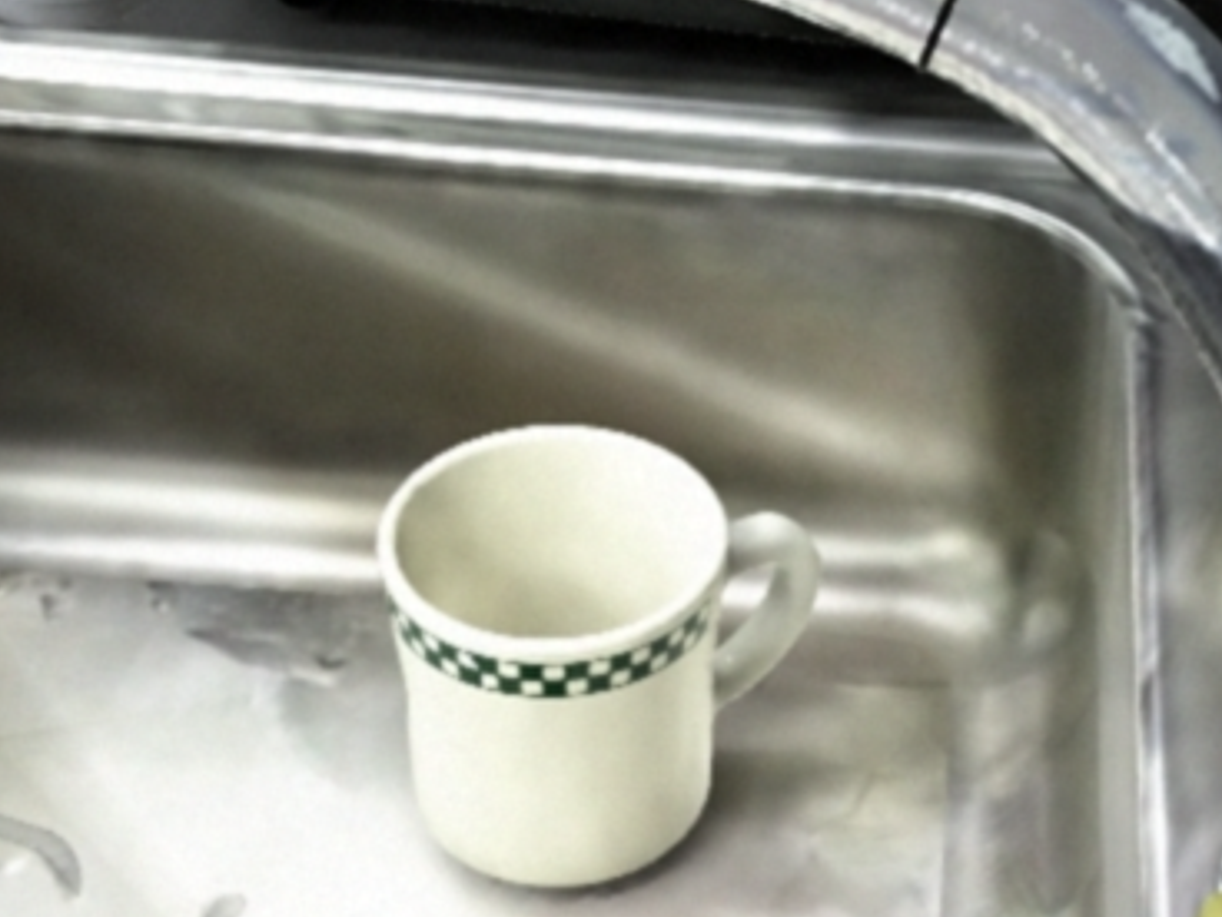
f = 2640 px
Operator: What width must the gripper clear to close on the white mug near 516,553?
[A] 9.4 centimetres
[B] 5.3 centimetres
[C] 16.8 centimetres
[D] 29.9 centimetres
Robot: A
Operator: Tell me the distance from the viewpoint to the white mug near 516,553.
[A] 39.7 centimetres
[B] 66.5 centimetres
Robot: B
